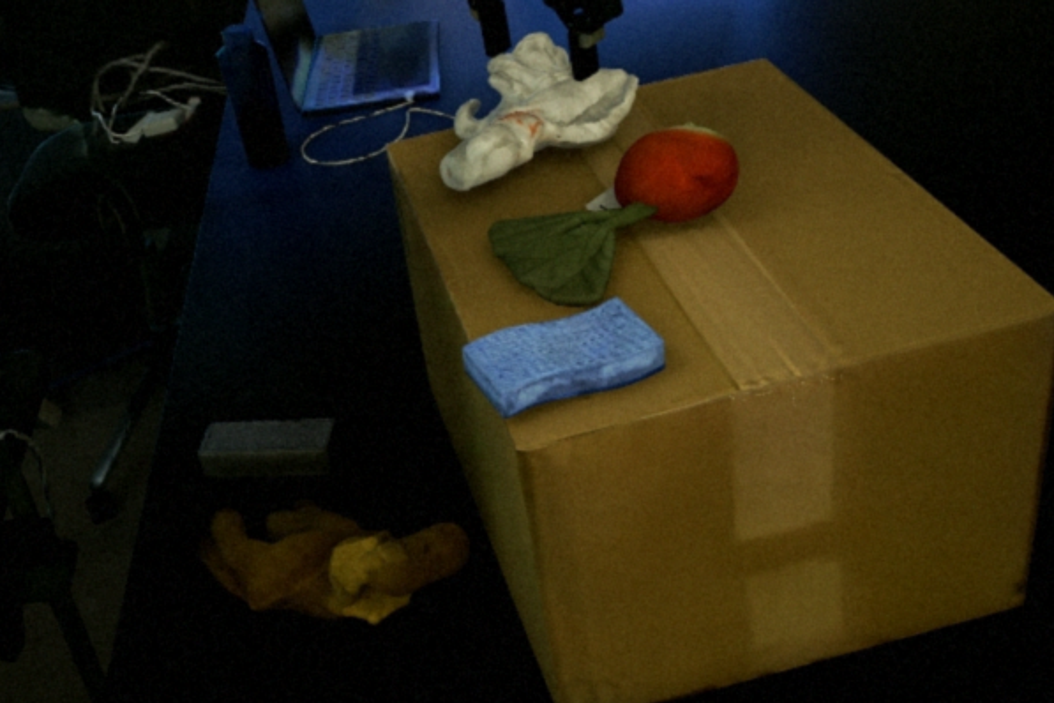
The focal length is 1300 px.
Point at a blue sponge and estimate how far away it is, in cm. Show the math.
Position in the image: (624, 343)
Opposite edges: (475, 382), (655, 332)
Apparent span = √((655 - 475)² + (382 - 332)²) = 187 px
True span ≈ 11.7 cm
Depth = focal length · true span / apparent span = 1300 · 11.7 / 187 = 81.3 cm
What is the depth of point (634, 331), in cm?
82.1
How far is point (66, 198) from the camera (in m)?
2.440
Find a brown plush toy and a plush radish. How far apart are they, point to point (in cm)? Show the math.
Brown plush toy: pixel (359, 582), depth ≈ 100.3 cm
Plush radish: pixel (546, 244), depth ≈ 93.9 cm
Difference across the image ≈ 28.9 cm
Depth difference = 100.3 - 93.9 = 6.4 cm
Straight-line distance = √(difference across the image² + depth difference²) = √(28.9² + 6.4²) = 29.6 cm
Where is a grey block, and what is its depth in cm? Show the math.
Position in the image: (283, 447)
Opposite edges: (197, 451), (338, 445)
Apparent span = √((338 - 197)² + (451 - 445)²) = 141 px
True span ≈ 13.1 cm
Depth = focal length · true span / apparent span = 1300 · 13.1 / 141 = 120.8 cm
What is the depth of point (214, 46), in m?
2.723
